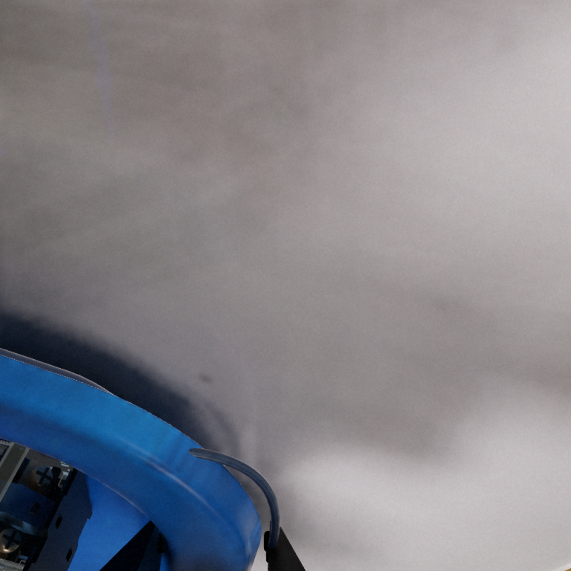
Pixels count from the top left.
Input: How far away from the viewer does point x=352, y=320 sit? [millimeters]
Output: The camera is 97 mm from point x=352, y=320.
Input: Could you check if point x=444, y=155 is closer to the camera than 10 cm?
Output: yes
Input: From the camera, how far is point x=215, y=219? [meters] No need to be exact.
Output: That's 0.09 m.
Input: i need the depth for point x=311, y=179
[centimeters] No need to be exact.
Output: 8 cm or so.
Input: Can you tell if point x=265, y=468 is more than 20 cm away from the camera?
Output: no
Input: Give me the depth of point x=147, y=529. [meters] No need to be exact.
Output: It's about 0.12 m away.
